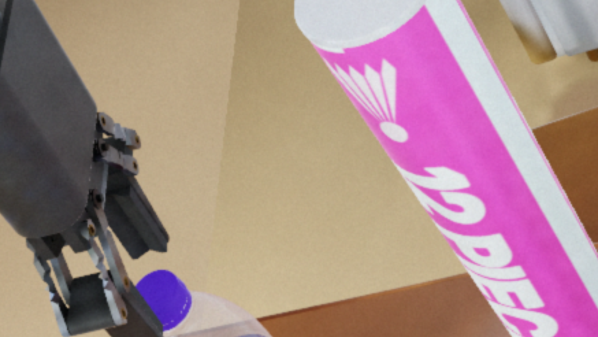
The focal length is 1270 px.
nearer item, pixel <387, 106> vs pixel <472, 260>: Pixel <387, 106>
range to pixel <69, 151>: 60.8 cm
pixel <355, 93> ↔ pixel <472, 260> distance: 14.0 cm
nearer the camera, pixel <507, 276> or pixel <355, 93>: Pixel <355, 93>
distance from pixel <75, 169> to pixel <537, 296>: 25.6 cm
